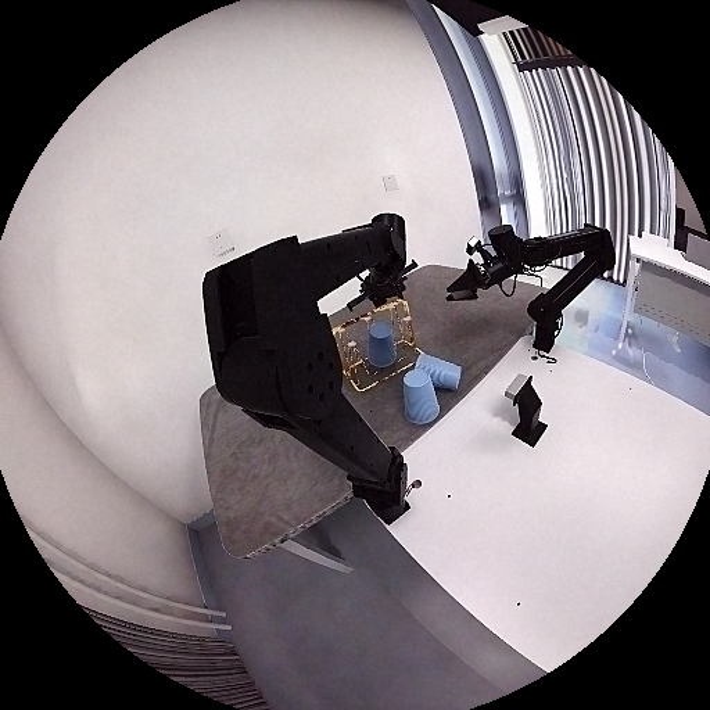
(1) Is the blue cup seen at (416, 405) nearer to the camera than pixel (547, 465), or the other way round? Answer in a sentence.
Solution: Of pixel (547, 465) and the blue cup seen at (416, 405), the lower depth value goes to pixel (547, 465).
(2) What's the depth of pixel (144, 283) in this frame? Roughly is fine. Tell me briefly.
Solution: Pixel (144, 283) is at a depth of 70 centimetres.
(3) Estimate the true distance between pixel (99, 253) and the blue cup seen at (416, 405). Roughly is fine. Answer in a sentence.
Solution: Taking depth into account, pixel (99, 253) and the blue cup seen at (416, 405) are 116 centimetres apart.
